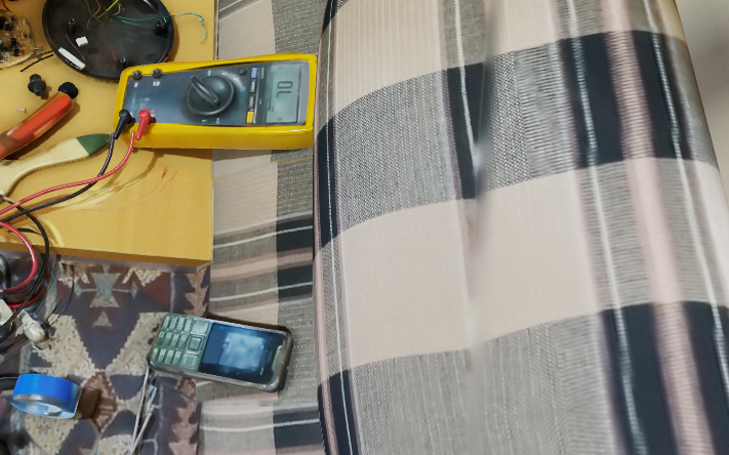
1. How far does the yellow multimeter located at [270, 94] lie from the point of view of this shot? Say it as you would aloud.
Seventy-three centimetres
2. is the blue tape roll located at [42, 398] more distant from the lens than point [105, 0]
Write 1 for yes and 0 for no.
0
3. Can you tell how far the paint brush located at [12, 170] is from the camera? Say it as you would aloud.
Seventy centimetres
4. What's the distance to point [175, 337] from the camera position? Say it as you would aloud.
Sixty-nine centimetres
5. camera to point [12, 172] distance pls
Say it as you would aloud.
Seventy centimetres
6. What's the depth to point [290, 134]? Say it as you would aloud.
Seventy-one centimetres
7. What's the distance from my viewpoint to point [1, 124]? Say it as you would aloud.
Seventy-two centimetres
8. Point [30, 251]: less than 50 centimetres from camera? Write 1 for yes and 0 for no.
0
